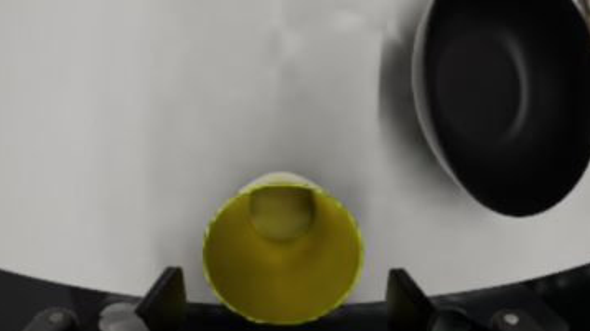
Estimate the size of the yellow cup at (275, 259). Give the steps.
True size ≈ 7.8 cm
Endpoints: (228, 307), (336, 199)
Size in pixels = √((336 - 228)² + (307 - 199)²) = 153 px
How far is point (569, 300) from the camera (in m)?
0.631
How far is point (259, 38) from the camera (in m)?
0.206
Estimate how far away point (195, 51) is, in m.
0.207
